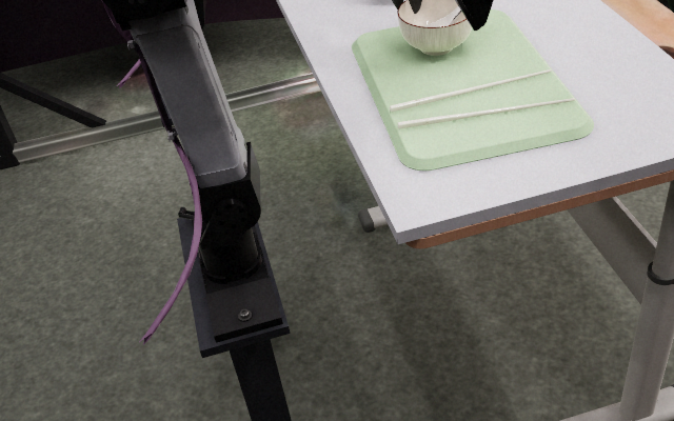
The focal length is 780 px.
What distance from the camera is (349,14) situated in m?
1.368

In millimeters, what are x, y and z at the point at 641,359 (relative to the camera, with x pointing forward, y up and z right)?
(1306, -249, 509)

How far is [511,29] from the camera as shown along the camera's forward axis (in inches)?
48.80

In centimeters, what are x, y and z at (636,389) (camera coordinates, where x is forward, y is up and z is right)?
(136.0, -31.2, 52.1)

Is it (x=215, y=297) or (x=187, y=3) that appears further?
(x=215, y=297)

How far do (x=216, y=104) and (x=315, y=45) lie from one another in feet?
1.920

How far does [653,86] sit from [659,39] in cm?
17.2

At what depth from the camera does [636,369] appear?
132.9 centimetres

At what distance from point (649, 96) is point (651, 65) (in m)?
0.081

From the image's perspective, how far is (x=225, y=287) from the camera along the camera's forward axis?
34.52 inches

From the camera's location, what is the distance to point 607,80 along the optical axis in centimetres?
112.6

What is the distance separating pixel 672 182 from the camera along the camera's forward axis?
42.36 inches

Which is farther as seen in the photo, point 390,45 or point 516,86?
point 390,45

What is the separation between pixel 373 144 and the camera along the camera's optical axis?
3.519 feet

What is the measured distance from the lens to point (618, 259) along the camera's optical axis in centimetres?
137.9

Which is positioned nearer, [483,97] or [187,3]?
[187,3]

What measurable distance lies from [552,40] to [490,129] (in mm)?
275
